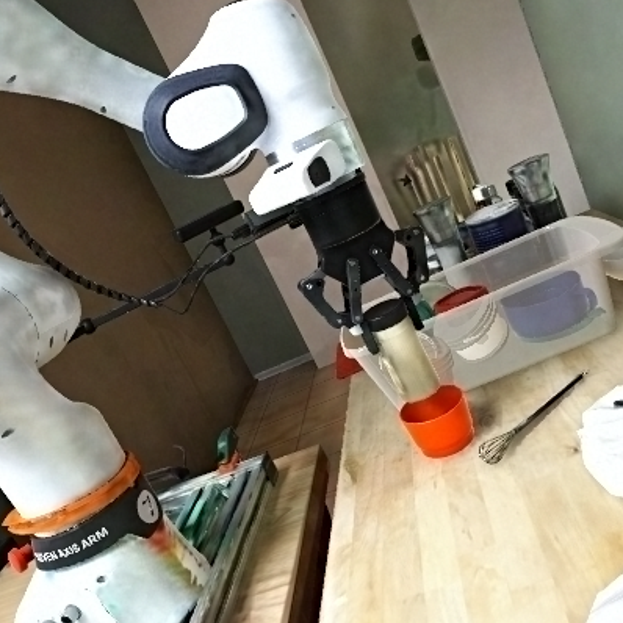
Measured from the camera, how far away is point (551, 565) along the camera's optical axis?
443 millimetres

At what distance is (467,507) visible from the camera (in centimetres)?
54.6

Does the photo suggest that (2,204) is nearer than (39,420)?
No

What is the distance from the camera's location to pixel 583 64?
0.95m

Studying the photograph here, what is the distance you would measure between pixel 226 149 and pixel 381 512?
1.252ft

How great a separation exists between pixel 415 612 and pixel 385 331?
10.24 inches

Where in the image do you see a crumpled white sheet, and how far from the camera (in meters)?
(608, 434), 0.536 meters

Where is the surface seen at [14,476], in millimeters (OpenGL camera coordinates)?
(-269, -150, -551)

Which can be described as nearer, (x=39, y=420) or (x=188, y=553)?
(x=39, y=420)

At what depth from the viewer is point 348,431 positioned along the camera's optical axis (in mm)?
798

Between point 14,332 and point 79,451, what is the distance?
0.13m

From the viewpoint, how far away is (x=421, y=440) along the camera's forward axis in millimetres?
637

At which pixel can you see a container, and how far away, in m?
[567, 296], 0.696 m

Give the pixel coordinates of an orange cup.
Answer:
(437,437)

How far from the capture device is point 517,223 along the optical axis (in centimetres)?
89.7

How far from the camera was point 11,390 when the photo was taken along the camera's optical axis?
51.7 centimetres

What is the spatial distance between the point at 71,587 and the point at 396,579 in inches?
12.30

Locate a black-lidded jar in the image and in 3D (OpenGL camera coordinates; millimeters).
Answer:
(409,362), at (102, -53, -617)

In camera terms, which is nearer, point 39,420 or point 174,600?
point 39,420

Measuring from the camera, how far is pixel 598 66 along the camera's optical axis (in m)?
0.89

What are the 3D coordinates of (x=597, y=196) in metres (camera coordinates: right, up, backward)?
(0.562, 0.226, -1.158)
